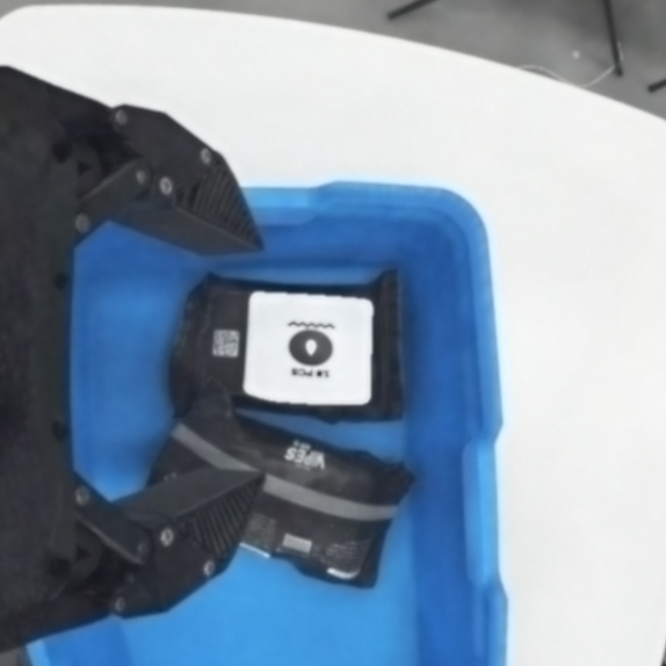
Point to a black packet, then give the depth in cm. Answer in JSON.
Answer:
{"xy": [308, 328], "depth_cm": 26.5}

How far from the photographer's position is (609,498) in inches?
12.73

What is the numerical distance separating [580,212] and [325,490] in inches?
9.97

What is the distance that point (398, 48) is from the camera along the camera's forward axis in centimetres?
32.2

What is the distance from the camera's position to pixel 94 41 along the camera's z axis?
294 millimetres

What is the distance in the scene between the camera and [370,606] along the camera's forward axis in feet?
0.968

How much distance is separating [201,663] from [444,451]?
0.672ft

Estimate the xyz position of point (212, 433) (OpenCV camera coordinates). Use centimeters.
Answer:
(-6.1, 5.0, 25.8)

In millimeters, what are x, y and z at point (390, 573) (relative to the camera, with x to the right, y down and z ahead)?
(31, 148, 298)

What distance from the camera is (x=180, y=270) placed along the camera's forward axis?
0.290 metres

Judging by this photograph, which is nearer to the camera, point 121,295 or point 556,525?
point 121,295

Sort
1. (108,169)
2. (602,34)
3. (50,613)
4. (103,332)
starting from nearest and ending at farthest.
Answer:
(50,613) → (108,169) → (103,332) → (602,34)

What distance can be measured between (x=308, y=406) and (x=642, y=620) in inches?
12.69

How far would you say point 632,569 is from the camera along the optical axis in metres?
0.323

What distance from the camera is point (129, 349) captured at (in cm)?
28.6

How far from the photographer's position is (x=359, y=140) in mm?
314

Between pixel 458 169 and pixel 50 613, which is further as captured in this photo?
pixel 458 169

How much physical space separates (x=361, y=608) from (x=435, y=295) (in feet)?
0.642
